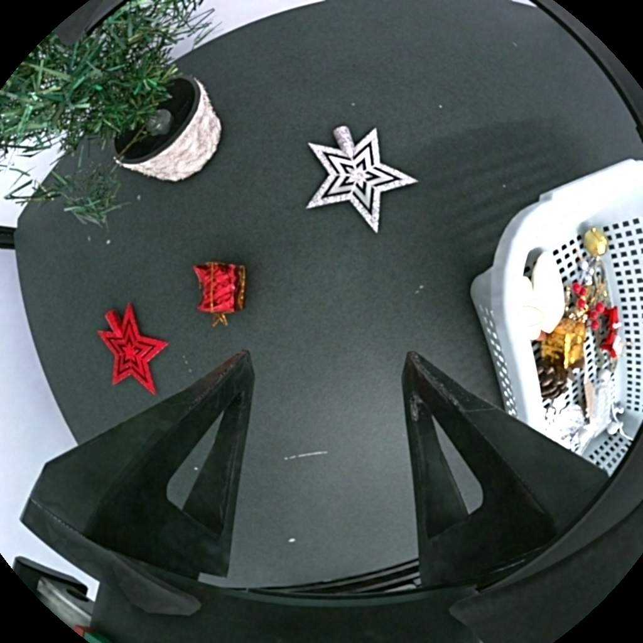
Work out how far left or right the red gift box ornament located at (215, 283) is from the claw.
A) right: 3.2 inches B) left: 3.2 inches

B

Which way to the silver star ornament located at (348, 151) from the tool tip, left or right?
A) left B) right

B

Which way is the gold gift box ornament located at (554, 347) from the gripper, left or right?
A) left B) right

B

What's the horizontal offset of the surface at (522, 118) from the tool tip in this view?
A) left: 8.3 inches B) right: 8.3 inches

B

Based on this wrist cam shot, is the surface at (151, 282) left of where the TCP is now?
A) No B) Yes

B

Along the gripper's forward direction, how far do the fingertips have left to the silver star ornament located at (348, 151)?
A) 3.9 inches B) 6.4 inches C) 10.4 inches D) 2.4 inches

B

